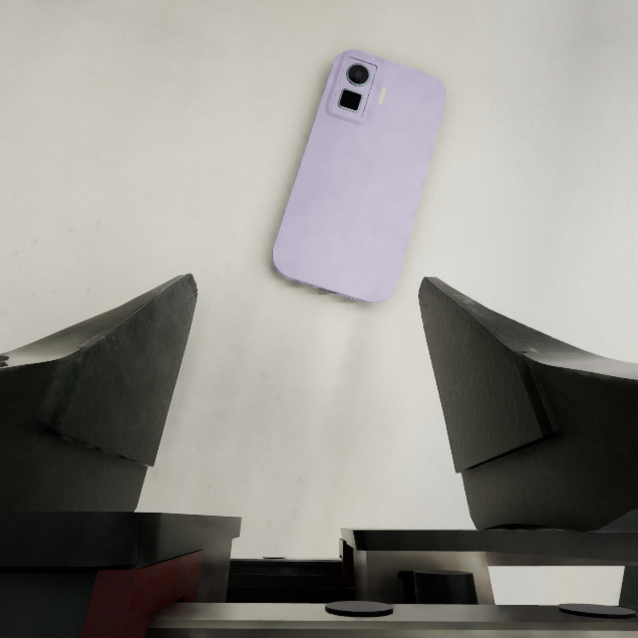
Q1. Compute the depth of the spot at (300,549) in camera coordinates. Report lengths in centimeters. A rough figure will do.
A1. That's 23 centimetres.

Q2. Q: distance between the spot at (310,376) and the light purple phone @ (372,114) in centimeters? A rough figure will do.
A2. Estimated: 16 centimetres.

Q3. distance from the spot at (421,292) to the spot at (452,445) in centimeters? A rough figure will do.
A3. It's about 6 centimetres.

